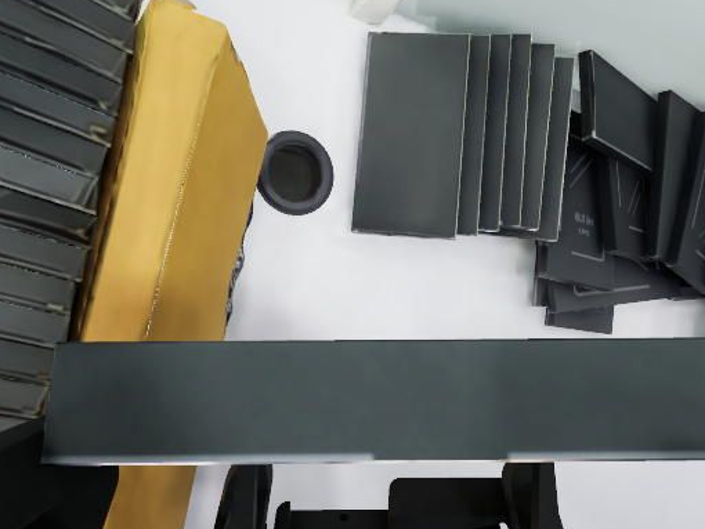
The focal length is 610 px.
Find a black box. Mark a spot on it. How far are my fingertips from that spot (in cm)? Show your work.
Where the fingertips would meet: pixel (427, 436), depth ~ 8.8 cm
Black box: pixel (122, 406), depth ~ 7.1 cm
Forward = object depth - fingertip depth = 7.1 - 8.8 = -1.7 cm
Right of the fingertips ~ -3.7 cm
Down from the fingertips ~ -0.9 cm
Total distance = sqrt(forward**2 + right**2 + down**2) = sqrt((-1.7)**2 + (-3.7)**2 + (-0.9)**2) = 4.2 cm
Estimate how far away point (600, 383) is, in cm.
7.2
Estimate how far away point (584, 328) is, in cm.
67.9
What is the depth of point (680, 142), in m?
0.667
